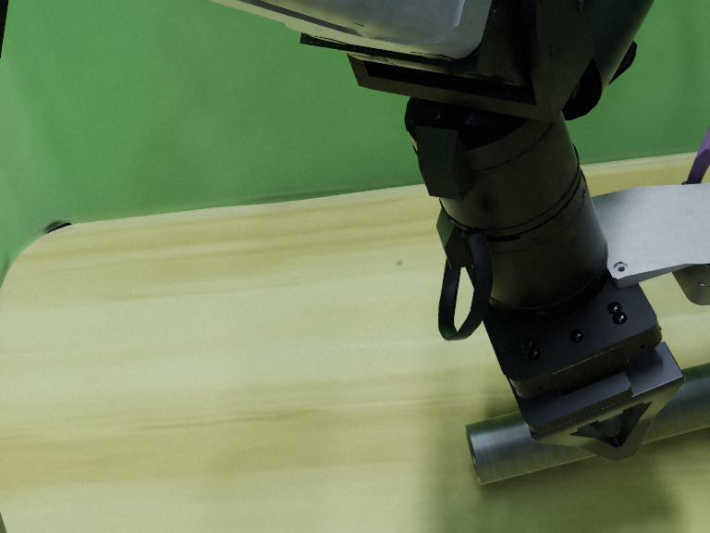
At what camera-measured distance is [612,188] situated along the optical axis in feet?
2.320

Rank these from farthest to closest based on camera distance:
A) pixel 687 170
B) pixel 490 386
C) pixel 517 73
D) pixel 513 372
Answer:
pixel 687 170 > pixel 490 386 > pixel 513 372 > pixel 517 73

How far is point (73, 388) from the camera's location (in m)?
0.669

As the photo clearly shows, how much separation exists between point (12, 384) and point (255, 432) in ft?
0.598

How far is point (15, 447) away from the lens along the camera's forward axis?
0.641 metres

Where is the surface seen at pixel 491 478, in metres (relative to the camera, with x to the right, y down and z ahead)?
(0.070, 0.109, 0.538)

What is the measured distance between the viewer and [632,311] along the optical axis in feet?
1.409

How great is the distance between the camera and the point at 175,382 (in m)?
0.654

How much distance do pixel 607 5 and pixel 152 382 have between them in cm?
37.9

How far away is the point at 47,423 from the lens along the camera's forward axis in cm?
65.0

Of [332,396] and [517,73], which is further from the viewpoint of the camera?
[332,396]

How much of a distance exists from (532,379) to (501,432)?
113 millimetres

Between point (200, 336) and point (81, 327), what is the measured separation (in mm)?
91

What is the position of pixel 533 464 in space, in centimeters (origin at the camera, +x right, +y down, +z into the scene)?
(9.2, 10.2, 53.6)

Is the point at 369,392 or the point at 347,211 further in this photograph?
the point at 347,211

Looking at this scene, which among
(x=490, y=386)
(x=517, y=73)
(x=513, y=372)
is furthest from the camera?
(x=490, y=386)

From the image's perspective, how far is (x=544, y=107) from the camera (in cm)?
34.9

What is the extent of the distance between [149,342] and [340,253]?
142 mm

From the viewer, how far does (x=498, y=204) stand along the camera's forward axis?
0.393 m

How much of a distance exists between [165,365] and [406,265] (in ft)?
0.556

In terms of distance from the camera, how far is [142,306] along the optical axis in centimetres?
71.4

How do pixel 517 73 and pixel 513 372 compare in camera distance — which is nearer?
pixel 517 73

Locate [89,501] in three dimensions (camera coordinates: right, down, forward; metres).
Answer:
(-0.152, 0.134, 0.598)
